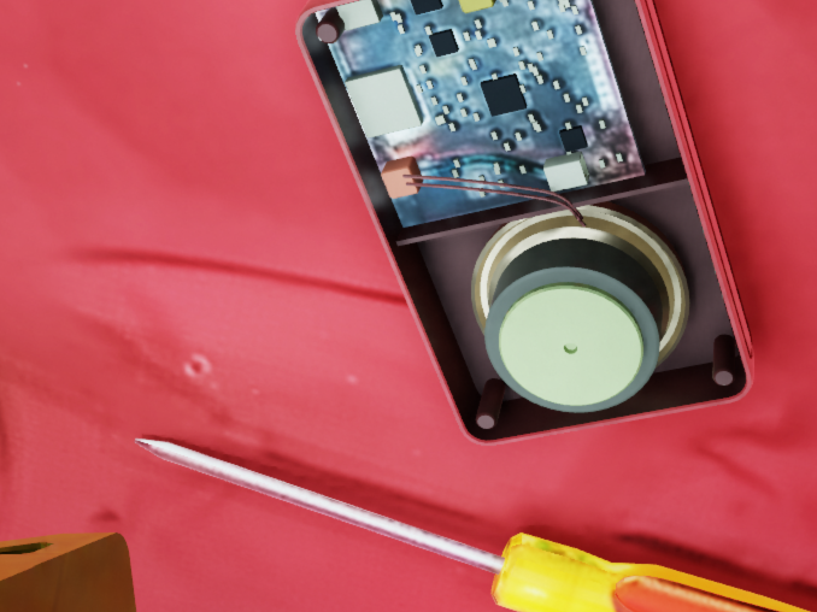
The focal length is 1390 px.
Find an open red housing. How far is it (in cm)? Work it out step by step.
Location: (512, 80)
Edge pixels: (378, 236), (696, 143)
Size in pixels = sqrt((696 - 378)**2 + (236 - 143)**2) = 331 px
True size ~ 7.1 cm
Depth = focal length * true size / size in pixels = 1390 * 7.1 / 331 = 29.8 cm
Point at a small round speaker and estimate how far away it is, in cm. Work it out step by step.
Location: (591, 323)
Edge pixels: (482, 331), (687, 287)
Size in pixels = sqrt((687 - 482)**2 + (331 - 287)**2) = 210 px
True size ~ 4.7 cm
Depth = focal length * true size / size in pixels = 1390 * 4.7 / 210 = 31.1 cm
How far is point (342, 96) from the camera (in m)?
0.287
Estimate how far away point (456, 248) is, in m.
0.311
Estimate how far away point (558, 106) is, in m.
0.285
